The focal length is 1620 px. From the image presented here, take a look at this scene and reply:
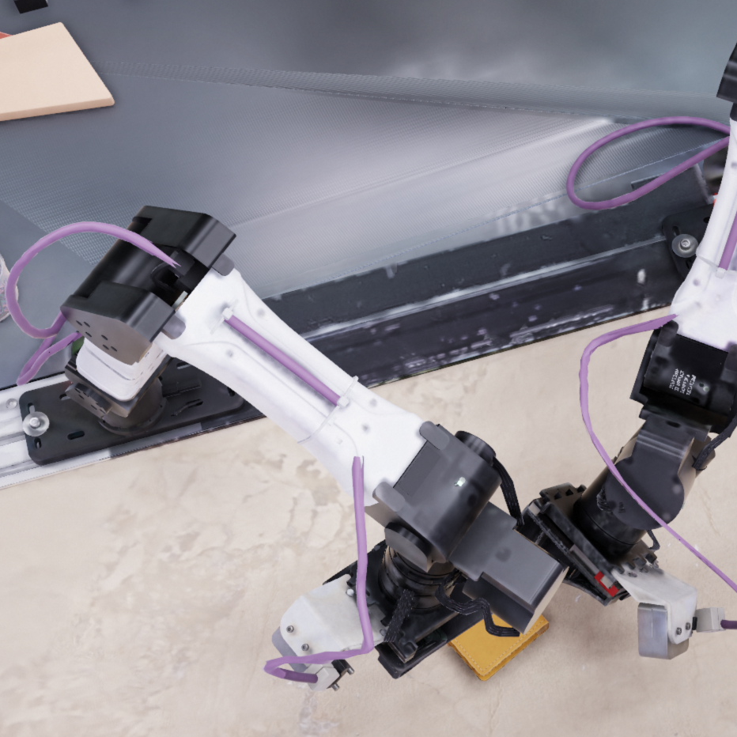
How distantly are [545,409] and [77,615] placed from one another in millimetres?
447

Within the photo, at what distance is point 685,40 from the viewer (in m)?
1.571

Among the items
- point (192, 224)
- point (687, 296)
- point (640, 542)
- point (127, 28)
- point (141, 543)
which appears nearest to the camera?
point (192, 224)

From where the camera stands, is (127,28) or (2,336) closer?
(2,336)

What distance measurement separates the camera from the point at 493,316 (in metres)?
1.474

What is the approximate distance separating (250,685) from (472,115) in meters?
0.583

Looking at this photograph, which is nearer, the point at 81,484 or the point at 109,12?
the point at 81,484

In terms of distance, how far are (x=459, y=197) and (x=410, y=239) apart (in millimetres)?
63

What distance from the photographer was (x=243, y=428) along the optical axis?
1459 millimetres

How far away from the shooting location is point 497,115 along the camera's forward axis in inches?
61.32

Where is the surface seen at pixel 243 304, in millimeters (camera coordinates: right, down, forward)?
(-80, -41, 1038)

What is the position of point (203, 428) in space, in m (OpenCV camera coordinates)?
(-0.148, 0.054, 1.457)

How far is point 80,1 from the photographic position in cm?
166.0

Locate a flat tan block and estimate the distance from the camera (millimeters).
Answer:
(32, 86), 1605 millimeters

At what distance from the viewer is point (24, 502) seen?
4.760 ft

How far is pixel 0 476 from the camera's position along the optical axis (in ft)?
4.816

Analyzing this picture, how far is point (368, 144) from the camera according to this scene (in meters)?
1.558

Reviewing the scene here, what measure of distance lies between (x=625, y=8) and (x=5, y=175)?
0.627 m
